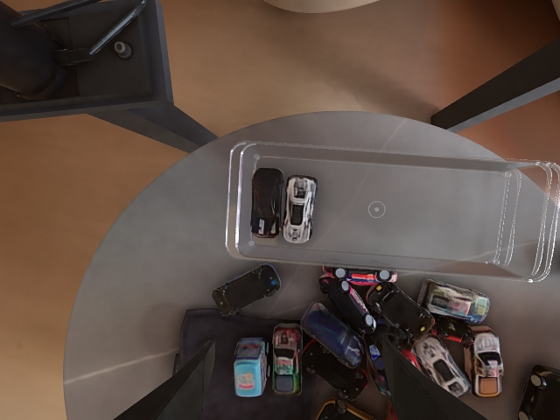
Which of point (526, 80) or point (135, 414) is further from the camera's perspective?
point (526, 80)

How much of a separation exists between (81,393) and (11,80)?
31.4 centimetres

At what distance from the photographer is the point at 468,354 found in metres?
0.210

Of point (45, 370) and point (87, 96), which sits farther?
point (45, 370)

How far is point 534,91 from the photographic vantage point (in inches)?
12.44

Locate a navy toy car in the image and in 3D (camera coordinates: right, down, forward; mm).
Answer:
(330,327), at (48, 110, 206)

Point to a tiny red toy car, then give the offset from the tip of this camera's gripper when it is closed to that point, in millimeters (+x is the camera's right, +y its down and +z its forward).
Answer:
(443, 325), offset (149, 31, 91)

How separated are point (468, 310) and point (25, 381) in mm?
1141

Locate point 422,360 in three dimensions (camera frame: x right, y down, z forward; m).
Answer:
(0.142, 0.149, 0.213)

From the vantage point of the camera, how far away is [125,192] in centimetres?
66.1

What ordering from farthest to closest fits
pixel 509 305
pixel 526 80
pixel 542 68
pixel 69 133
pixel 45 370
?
pixel 45 370
pixel 69 133
pixel 526 80
pixel 542 68
pixel 509 305

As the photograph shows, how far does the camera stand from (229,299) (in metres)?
0.220

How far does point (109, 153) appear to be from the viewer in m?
0.659

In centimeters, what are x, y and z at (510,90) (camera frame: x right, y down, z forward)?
(38.3, -19.7, 34.5)

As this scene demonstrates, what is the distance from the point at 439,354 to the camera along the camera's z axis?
209 millimetres

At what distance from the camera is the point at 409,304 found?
204 millimetres

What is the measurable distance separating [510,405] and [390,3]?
815 mm

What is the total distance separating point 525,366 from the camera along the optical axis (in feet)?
0.705

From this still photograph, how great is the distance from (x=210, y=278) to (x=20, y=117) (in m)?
0.254

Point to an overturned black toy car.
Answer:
[549,397]
